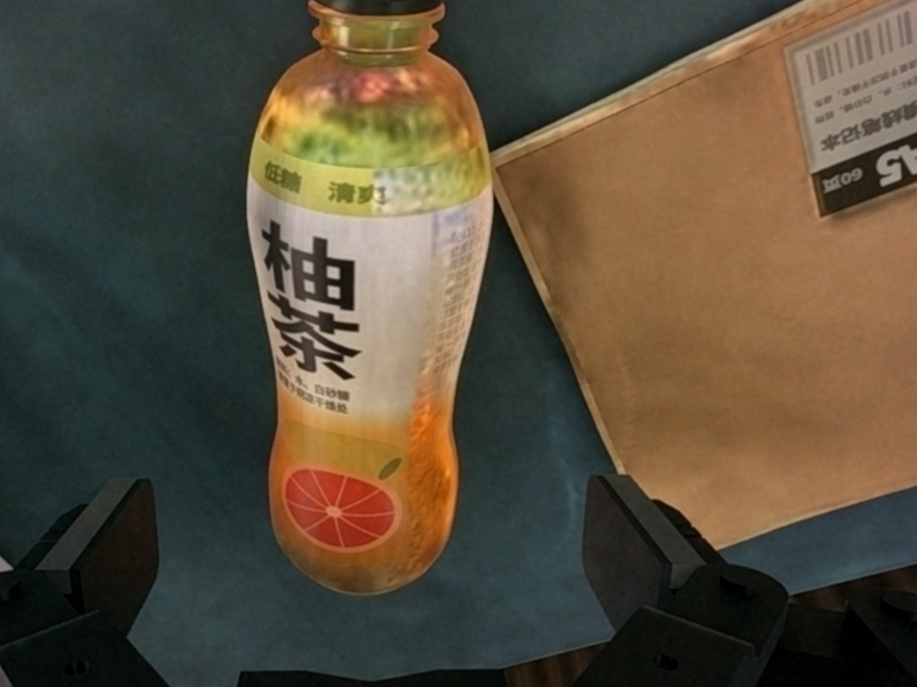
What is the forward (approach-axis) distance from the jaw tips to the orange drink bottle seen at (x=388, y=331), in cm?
Roughly 4.8 cm.
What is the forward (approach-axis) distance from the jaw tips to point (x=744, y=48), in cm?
Roughly 8.0 cm.
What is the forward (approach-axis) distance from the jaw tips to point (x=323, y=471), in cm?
Roughly 7.3 cm.
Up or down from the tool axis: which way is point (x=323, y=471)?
Down.
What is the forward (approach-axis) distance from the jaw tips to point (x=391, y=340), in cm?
Roughly 4.9 cm.
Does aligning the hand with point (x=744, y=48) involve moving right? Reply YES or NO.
YES.
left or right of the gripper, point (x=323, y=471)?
Left.
